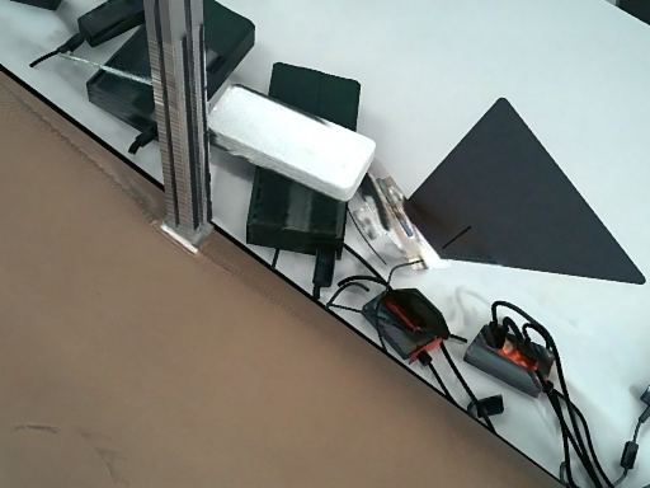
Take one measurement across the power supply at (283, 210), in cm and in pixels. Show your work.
Real span ~ 12.6 cm
Opposite edges: (250, 204), (346, 221)
Apparent span = sqrt((346 - 250)**2 + (221 - 204)**2) = 97 px
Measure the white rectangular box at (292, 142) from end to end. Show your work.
Real span ~ 22.3 cm
Opposite edges: (213, 108), (364, 174)
Apparent span = sqrt((364 - 213)**2 + (174 - 108)**2) = 165 px
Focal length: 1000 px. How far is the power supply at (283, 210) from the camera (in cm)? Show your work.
Depth = focal length * real span / apparent span = 1000 * 12.6 / 97 = 129.9 cm
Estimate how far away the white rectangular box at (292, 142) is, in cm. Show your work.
Depth = focal length * real span / apparent span = 1000 * 22.3 / 165 = 135.2 cm
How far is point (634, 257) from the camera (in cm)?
136.4
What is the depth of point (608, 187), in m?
1.43
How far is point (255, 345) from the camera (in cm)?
122.8
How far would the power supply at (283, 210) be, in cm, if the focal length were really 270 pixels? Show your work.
Depth = focal length * real span / apparent span = 270 * 12.6 / 97 = 35.1 cm
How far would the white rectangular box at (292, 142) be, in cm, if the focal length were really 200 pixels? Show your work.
Depth = focal length * real span / apparent span = 200 * 22.3 / 165 = 27.0 cm
